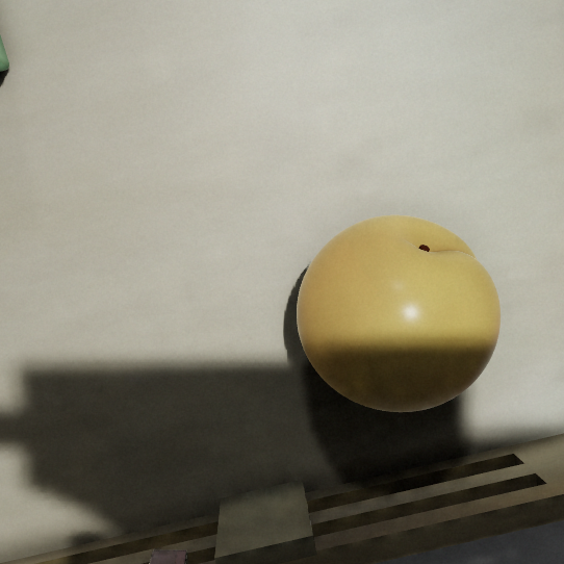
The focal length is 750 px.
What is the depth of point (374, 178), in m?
0.247
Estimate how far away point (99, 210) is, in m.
0.245
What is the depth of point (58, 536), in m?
0.268
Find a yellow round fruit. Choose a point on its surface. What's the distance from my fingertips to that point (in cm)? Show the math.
Where the fingertips would meet: pixel (383, 562), depth ≈ 16.7 cm
Yellow round fruit: pixel (439, 315), depth ≈ 19.6 cm
Ahead = object depth - fingertip depth = 19.6 - 16.7 = 2.9 cm
Right of the fingertips ≈ 1.8 cm
Down from the fingertips ≈ -5.7 cm
Distance = sqrt(ahead^2 + right^2 + down^2) = sqrt(2.9^2 + 1.8^2 + (-5.7)^2) = 6.6 cm
